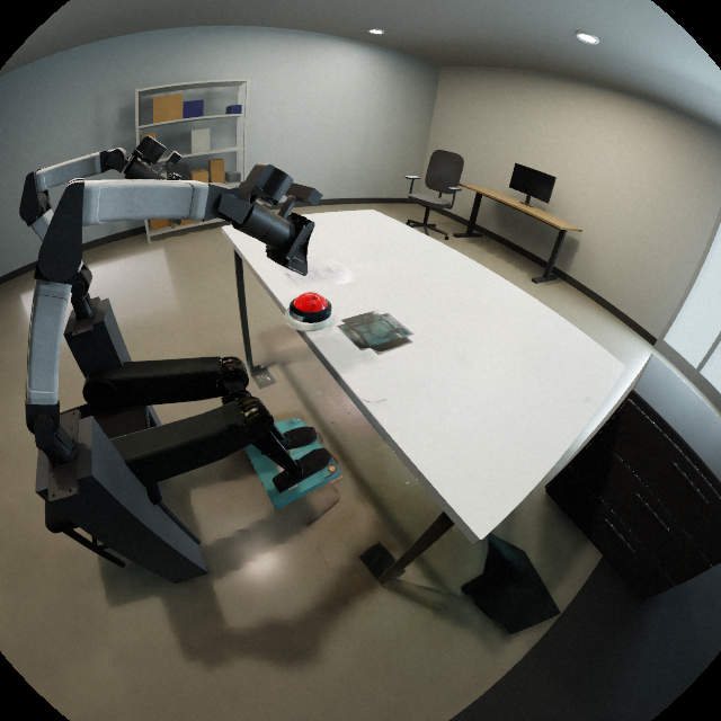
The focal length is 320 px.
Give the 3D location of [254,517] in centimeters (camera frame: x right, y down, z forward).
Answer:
(-40.1, 59.2, 105.7)

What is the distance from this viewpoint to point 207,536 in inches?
37.85

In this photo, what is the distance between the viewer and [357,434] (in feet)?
4.662

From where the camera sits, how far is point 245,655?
66.2 centimetres

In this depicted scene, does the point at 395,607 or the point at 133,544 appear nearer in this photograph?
the point at 133,544

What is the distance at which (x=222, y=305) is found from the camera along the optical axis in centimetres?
208.4

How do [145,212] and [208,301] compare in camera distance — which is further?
[208,301]

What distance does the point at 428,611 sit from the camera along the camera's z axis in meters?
0.850

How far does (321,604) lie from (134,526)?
0.672 meters

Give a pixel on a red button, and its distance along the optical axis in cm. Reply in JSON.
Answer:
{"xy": [309, 308], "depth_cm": 71.1}

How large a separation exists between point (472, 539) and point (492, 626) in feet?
2.752

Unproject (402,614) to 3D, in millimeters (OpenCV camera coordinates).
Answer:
(144, 863, 839)

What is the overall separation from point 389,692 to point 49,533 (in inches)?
57.11

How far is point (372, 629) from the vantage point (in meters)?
0.793

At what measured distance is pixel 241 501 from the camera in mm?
1097

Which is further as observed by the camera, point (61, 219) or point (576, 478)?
point (576, 478)

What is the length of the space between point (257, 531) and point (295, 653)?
0.477 m

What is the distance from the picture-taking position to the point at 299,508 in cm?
111.6
